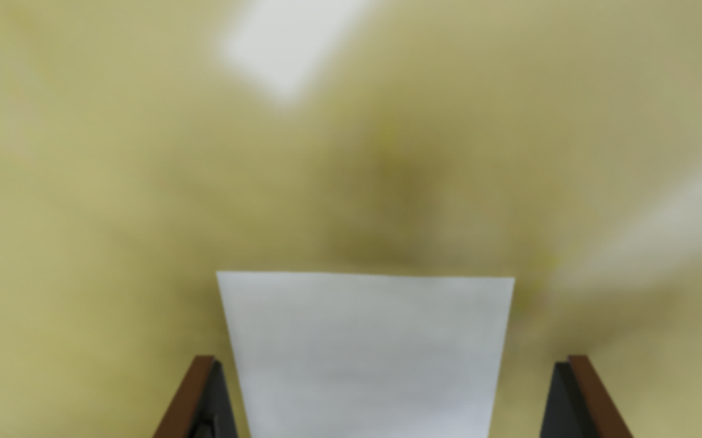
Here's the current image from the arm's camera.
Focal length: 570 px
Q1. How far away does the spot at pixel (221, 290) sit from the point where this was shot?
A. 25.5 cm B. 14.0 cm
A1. B

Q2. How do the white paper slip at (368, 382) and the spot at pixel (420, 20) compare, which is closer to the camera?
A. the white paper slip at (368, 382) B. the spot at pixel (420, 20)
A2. B

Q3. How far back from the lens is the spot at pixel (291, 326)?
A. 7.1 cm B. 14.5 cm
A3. B

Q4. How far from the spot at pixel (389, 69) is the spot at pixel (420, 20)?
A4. 1.1 cm

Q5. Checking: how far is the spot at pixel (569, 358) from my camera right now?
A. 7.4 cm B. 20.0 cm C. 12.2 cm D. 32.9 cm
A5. C

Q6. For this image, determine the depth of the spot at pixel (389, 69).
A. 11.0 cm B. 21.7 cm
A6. A

